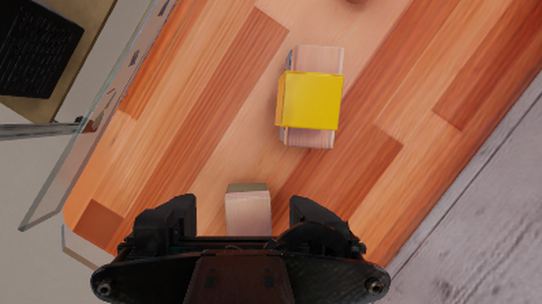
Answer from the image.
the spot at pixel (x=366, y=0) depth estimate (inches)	7.8
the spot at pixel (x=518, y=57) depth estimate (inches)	8.2
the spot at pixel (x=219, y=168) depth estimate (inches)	8.8
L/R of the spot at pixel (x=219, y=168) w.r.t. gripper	left
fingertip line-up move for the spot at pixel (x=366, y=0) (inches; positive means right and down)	[3.4, -5.3]
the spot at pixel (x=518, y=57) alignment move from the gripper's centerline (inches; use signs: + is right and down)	[7.9, -3.8]
